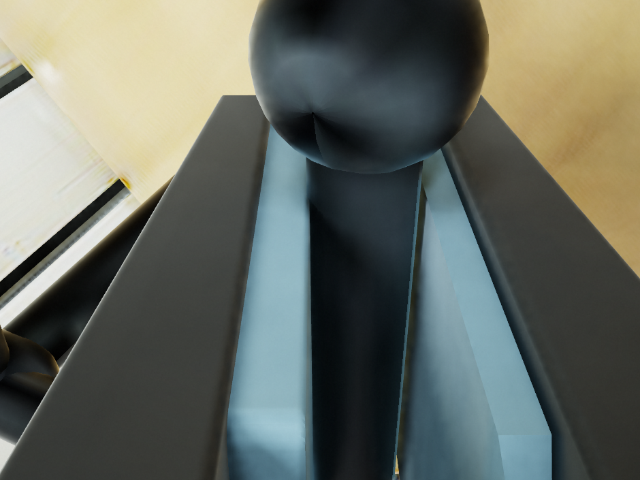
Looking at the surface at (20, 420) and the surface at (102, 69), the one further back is the surface at (102, 69).
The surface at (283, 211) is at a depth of 47 millimeters.
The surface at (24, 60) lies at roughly 419 millimeters from the camera.
